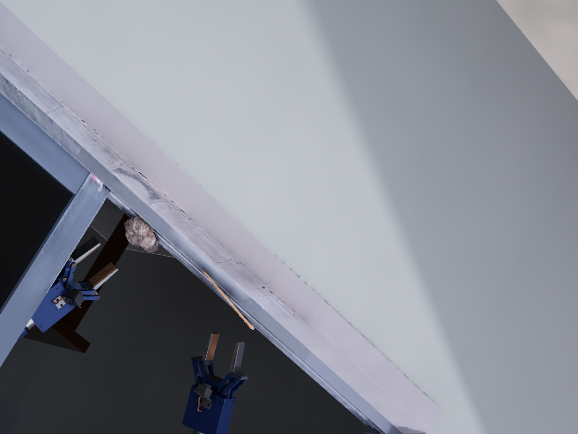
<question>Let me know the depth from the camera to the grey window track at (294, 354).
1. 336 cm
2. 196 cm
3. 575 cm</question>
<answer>1</answer>
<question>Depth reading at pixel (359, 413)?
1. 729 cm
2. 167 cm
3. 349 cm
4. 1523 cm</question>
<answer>3</answer>
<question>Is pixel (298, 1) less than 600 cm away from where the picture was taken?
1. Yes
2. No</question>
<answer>1</answer>
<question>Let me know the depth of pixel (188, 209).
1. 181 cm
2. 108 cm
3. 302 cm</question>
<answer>3</answer>
